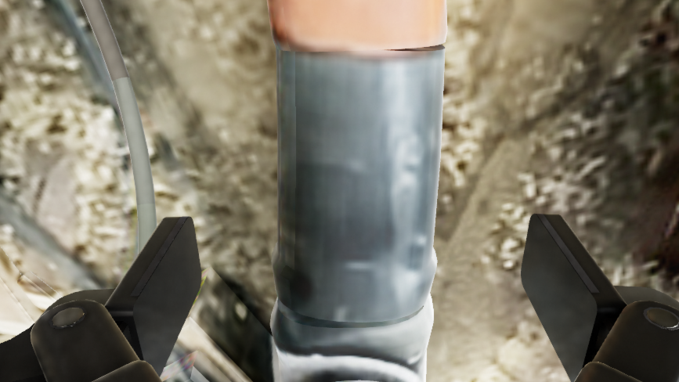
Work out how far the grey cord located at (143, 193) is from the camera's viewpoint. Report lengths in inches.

The range from the camera to the grey cord located at (143, 193) is 6.5 in.

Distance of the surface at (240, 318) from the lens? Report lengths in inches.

The camera sees the surface at (240, 318) at a depth of 9.2 in.

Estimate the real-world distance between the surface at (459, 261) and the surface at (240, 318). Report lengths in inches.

A string stretched from the surface at (459, 261) to the surface at (240, 318) would measure 4.2 in.

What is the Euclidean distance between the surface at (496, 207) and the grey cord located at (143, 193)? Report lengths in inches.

As the crow flies, the surface at (496, 207) to the grey cord located at (143, 193) is 5.6 in.

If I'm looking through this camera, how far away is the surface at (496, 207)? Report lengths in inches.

In camera coordinates, the surface at (496, 207) has a depth of 8.5 in.

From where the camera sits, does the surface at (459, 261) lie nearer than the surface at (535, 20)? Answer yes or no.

No.

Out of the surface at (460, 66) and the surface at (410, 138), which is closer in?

Comparing the surface at (460, 66) and the surface at (410, 138), the smaller distance from the camera belongs to the surface at (410, 138).

